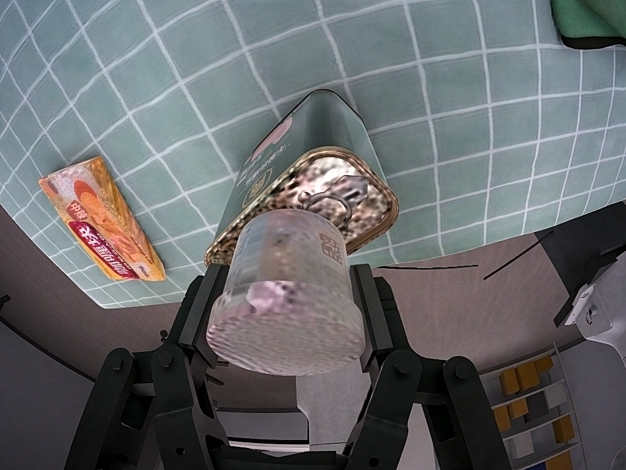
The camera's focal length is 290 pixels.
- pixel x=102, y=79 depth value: 0.14 metres.
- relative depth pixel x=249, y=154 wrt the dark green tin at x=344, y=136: 0.08 metres.
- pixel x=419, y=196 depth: 0.22 metres.
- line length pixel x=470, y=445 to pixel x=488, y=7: 0.22 metres.
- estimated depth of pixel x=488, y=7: 0.11 metres.
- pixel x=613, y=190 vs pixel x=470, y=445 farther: Pixel x=613, y=190.
